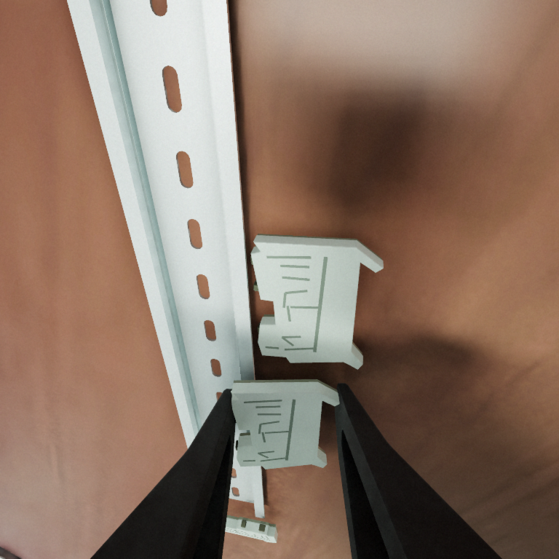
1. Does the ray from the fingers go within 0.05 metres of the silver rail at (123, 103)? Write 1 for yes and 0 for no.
0
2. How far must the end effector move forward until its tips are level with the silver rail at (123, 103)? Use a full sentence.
Moving straight along its axis, the tool tip reaches the level of the silver rail at (123, 103) after 1.3 centimetres.
